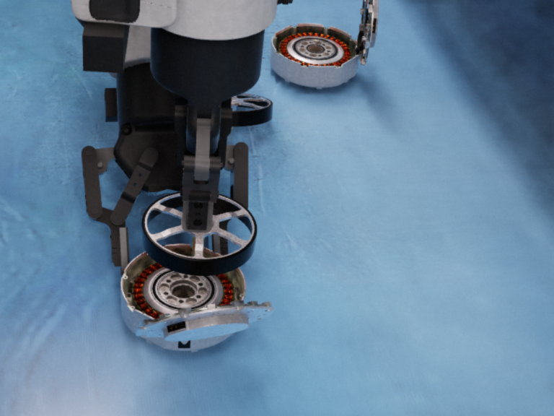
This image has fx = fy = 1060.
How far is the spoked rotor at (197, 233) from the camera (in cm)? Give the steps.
Physical span ≈ 8.5 cm
Opposite edges: (141, 230), (256, 238)
Span in the image = sqrt((256 - 141)^2 + (238 - 230)^2) = 115 px
Distance = focal length * physical span / span in the image = 1060 * 8.5 / 115 = 78.3 cm
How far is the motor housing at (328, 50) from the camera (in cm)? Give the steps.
Physical span ≈ 12.0 cm
Opposite edges: (273, 69), (376, 34)
Span in the image = sqrt((376 - 273)^2 + (69 - 34)^2) = 109 px
Distance = focal length * physical span / span in the image = 1060 * 12.0 / 109 = 116.7 cm
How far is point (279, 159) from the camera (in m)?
1.03
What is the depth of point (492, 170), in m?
1.04
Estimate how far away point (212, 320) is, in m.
0.71
